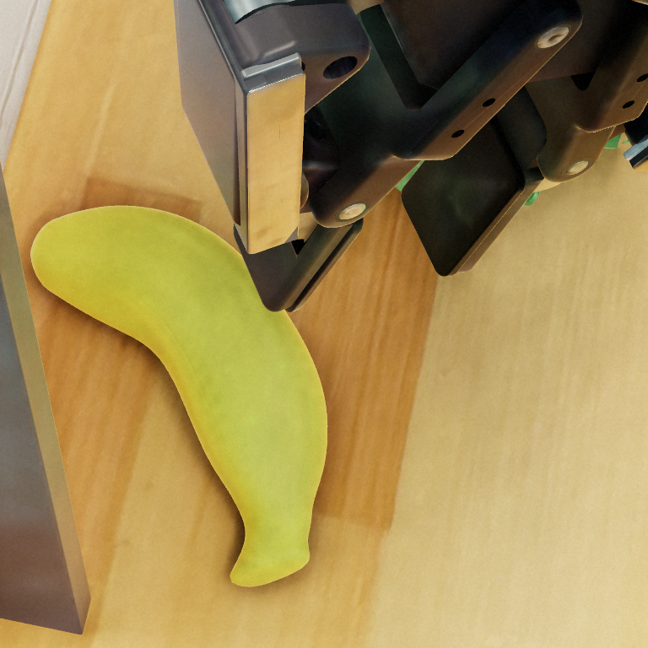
Camera-to-yellow banana at column 280, row 434 range, in centimetres? Round it. 45 cm
Could you work out the distance between the yellow banana at column 280, row 434 and the spot at column 153, row 136, in centimetres? Round it. 10 cm
Give me the range from the camera to the spot at column 153, row 136. I need it in centimetres. Round it. 51 cm
What distance separates the spot at column 62, row 2 from the camera, in centimetres? Round it. 53 cm
The spot at column 235, row 67 is how far from the spot at column 256, row 592, in centimetres? Round it. 18 cm
